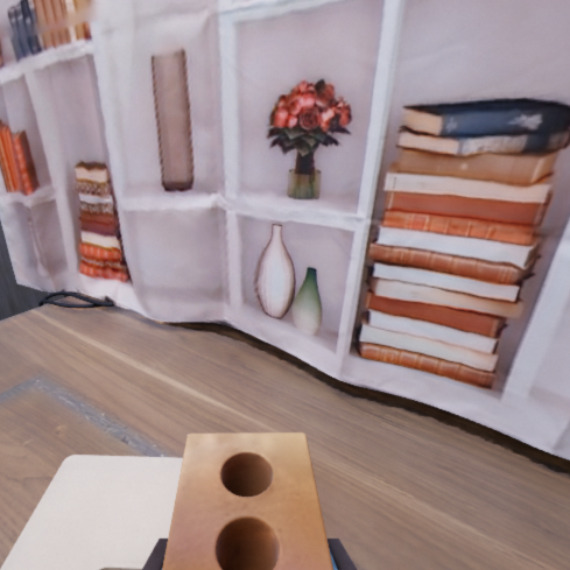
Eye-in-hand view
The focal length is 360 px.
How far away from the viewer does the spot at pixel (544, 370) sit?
0.359 metres
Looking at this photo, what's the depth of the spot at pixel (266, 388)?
0.463 metres
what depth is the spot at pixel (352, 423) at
0.418 metres
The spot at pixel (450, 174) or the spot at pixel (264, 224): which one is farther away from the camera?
the spot at pixel (264, 224)
